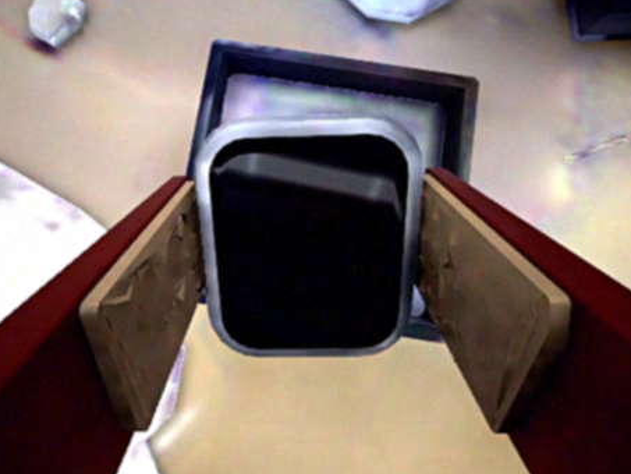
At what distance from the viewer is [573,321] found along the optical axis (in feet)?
0.11

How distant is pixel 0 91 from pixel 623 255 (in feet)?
1.26

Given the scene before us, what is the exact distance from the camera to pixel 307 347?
6.9 centimetres

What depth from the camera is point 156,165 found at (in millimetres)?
181

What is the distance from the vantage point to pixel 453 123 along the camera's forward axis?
0.13 metres

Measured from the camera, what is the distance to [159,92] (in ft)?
0.60

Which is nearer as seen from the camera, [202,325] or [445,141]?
[445,141]

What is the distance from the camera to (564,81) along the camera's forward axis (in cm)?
21.1

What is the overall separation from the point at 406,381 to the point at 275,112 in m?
0.16

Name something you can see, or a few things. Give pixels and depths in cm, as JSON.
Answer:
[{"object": "small white scrap", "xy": [53, 18], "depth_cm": 16.7}]

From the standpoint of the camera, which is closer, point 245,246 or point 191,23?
point 245,246

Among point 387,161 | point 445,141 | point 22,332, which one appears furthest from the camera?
point 445,141

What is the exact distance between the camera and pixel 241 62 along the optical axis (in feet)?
0.40

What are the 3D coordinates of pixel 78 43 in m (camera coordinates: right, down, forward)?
(-0.149, -0.121, 0.179)

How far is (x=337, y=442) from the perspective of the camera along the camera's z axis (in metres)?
0.18

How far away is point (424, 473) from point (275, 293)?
7.18 inches

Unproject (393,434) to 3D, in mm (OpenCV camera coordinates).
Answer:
(40, 107, 188)

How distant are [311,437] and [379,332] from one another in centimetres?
14.7
